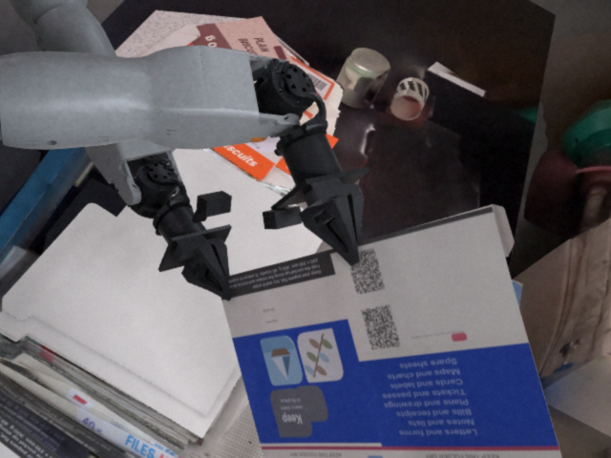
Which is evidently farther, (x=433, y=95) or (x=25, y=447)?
(x=433, y=95)

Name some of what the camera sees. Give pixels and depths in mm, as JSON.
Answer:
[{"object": "flattened biscuit box", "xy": [171, 23], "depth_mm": 1972}, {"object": "white offcut", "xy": [443, 71], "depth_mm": 2472}, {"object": "white rectangular sheet", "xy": [139, 384], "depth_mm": 1302}, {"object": "jar", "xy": [359, 71], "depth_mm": 2147}, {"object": "hollow striped cylinder", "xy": [413, 110], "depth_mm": 2288}]

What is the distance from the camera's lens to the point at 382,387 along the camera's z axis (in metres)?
0.968

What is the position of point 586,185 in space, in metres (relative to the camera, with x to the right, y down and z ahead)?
(0.909, -0.140, 2.685)

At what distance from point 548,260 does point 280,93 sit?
178.8cm

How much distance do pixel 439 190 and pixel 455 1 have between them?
88.8 centimetres

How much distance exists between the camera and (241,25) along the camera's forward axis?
205.5 centimetres

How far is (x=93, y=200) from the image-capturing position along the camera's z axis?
8.116ft

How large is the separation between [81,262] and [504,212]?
2.704 feet

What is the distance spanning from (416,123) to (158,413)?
4.147ft

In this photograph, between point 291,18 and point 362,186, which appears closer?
point 362,186

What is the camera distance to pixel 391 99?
90.99 inches

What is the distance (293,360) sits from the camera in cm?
108.3

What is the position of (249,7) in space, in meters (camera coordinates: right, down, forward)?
(-0.155, -0.617, 2.335)

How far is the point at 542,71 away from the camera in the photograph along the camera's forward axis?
8.778 ft

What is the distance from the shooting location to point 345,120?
218.9 cm

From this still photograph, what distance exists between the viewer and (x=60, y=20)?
1278mm

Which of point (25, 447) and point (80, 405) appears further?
point (80, 405)
